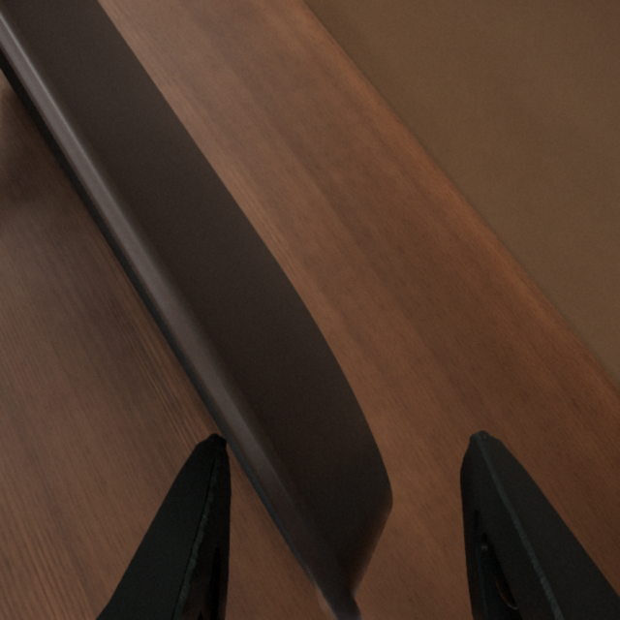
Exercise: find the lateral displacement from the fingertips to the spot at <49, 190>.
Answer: left: 17.3 cm
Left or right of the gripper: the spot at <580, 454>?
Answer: right
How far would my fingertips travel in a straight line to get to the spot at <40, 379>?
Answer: 29.9 cm
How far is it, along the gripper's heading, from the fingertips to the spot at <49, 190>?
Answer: 29.6 cm
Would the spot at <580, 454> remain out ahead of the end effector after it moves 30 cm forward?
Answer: no
